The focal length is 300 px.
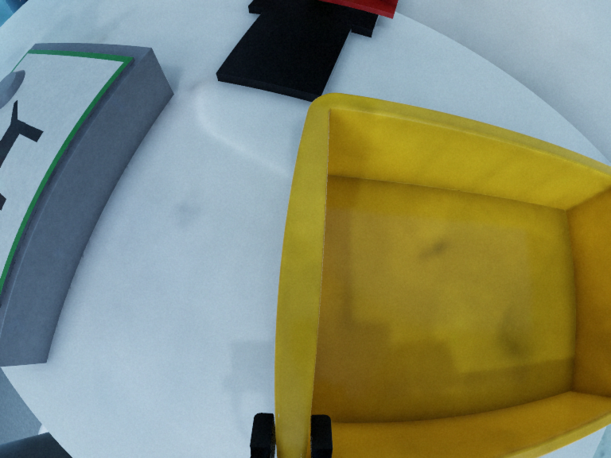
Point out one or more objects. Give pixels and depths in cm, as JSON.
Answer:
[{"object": "slab", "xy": [44, 297], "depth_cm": 14.9}]

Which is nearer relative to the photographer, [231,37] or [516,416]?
[516,416]

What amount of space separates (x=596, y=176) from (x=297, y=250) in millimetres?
218

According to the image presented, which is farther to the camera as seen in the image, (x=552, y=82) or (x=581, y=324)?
(x=552, y=82)

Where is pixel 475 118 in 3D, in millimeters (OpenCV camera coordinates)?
(150, -97, 225)

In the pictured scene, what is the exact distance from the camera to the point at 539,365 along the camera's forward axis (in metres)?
0.163

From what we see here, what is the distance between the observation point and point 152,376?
0.533ft

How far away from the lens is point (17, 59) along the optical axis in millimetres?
257

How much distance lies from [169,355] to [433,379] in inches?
6.64

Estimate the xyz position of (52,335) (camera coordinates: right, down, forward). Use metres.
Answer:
(-0.191, 0.081, 0.161)

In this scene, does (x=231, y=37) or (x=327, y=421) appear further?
(x=231, y=37)

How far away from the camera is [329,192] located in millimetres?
194

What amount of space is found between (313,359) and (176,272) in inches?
4.70

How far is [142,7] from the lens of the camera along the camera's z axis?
0.269 m

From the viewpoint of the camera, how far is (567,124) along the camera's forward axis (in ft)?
0.772

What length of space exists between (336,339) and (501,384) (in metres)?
0.127

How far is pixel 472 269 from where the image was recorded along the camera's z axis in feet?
0.600

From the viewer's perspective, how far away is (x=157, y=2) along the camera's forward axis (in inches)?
10.64
